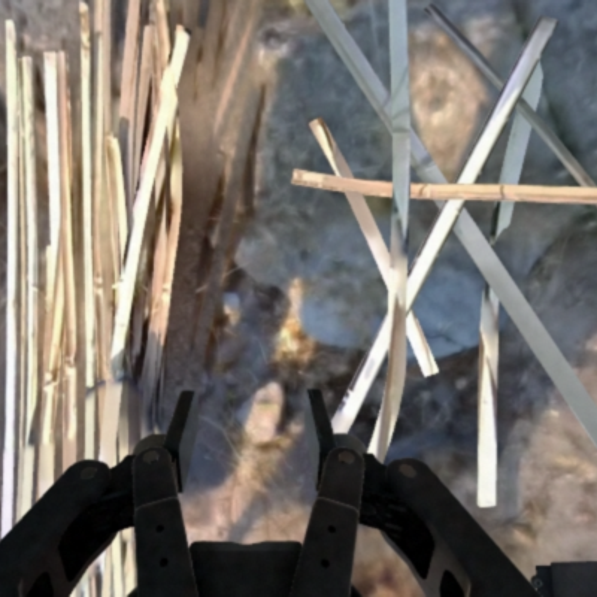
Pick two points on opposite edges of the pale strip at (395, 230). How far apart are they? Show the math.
True size ≈ 69.0 cm
Edge pixels: (384, 459), (406, 7)
Apparent size = √((406 - 384)² + (459 - 7)²) = 453 px
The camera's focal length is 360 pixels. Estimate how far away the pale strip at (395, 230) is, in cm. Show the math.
Distance from the camera = focal length × true size / apparent size = 360 × 69.0 / 453 = 54.8 cm
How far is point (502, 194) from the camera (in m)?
0.52
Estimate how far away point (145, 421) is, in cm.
61.2
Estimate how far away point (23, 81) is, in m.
0.63
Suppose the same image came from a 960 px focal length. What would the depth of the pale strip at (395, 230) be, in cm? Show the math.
Distance from the camera = focal length × true size / apparent size = 960 × 69.0 / 453 = 146.2 cm
